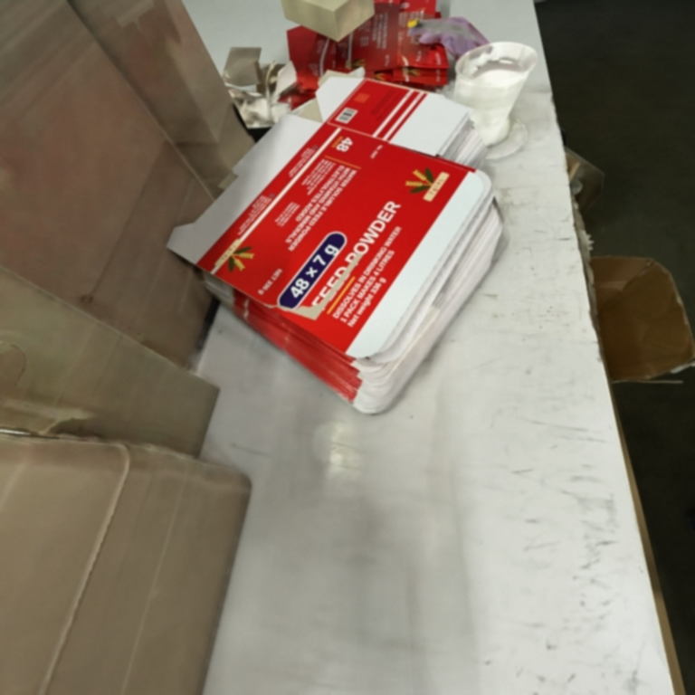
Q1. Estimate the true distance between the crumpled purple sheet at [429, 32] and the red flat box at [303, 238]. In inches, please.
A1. 16.5

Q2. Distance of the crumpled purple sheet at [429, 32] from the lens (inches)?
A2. 17.1

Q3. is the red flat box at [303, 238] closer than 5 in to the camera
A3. nope

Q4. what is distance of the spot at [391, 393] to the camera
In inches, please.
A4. 10.9

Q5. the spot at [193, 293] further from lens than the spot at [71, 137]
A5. yep

